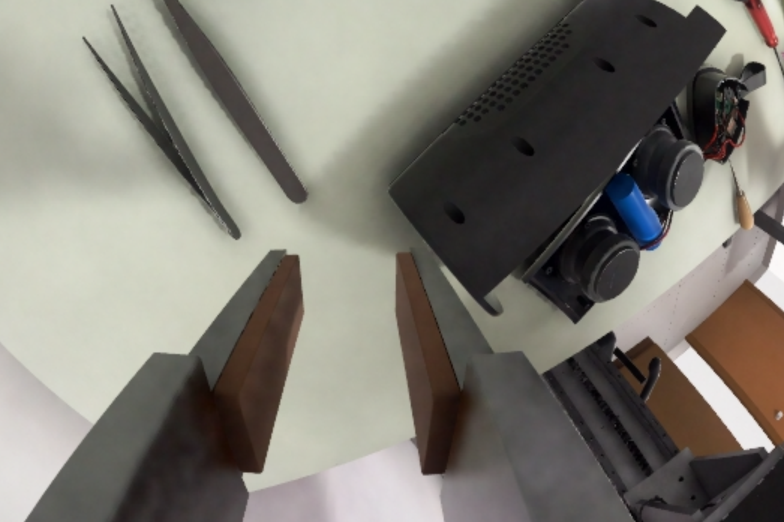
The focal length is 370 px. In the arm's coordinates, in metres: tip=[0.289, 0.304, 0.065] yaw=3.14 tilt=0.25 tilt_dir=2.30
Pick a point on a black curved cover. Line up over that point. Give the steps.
Black curved cover: pixel (510, 209)
Going straight down, the gripper lands at: (319, 169)
Offset right in the picture ≈ 0.057 m
Offset up in the picture ≈ 0.002 m
Picture right, in the arm's axes = (cos(yaw), sin(yaw)) = (cos(3.14), sin(3.14)) = (-1.000, 0.002)
Picture up, in the arm's axes = (-sin(yaw), cos(yaw)) = (-0.002, -1.000)
Move = offset right · picture right + offset up · picture up = 0.057 · (-1.000, 0.002) + 0.002 · (-0.002, -1.000) = (-0.057, -0.002) m
Goal = tip + move = (0.289, 0.304) + (-0.057, -0.002) = (0.232, 0.302) m
Length of the move = √((-0.057)² + (-0.002)²) = 0.057 m
Lined up to begin with (within 0.02 m)? 0.057 ≥ 0.02, so no
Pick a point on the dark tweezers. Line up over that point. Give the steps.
Dark tweezers: pixel (290, 177)
Going straight down, the gripper lands at: (319, 169)
Offset right in the picture ≈ -0.013 m
Offset up in the picture ≈ -0.001 m
Picture right, in the arm's axes = (cos(yaw), sin(yaw)) = (cos(3.14), sin(3.14)) = (-1.000, 0.002)
Picture up, in the arm's axes = (-sin(yaw), cos(yaw)) = (-0.002, -1.000)
Move = offset right · picture right + offset up · picture up = -0.013 · (-1.000, 0.002) + (-0.001) · (-0.002, -1.000) = (0.013, 0.001) m
Goal = tip + move = (0.289, 0.304) + (0.013, 0.001) = (0.302, 0.305) m
Length of the move = √(0.013² + 0.001²) = 0.013 m
Lined up to begin with (within 0.02 m)? 0.013 < 0.02, so yes
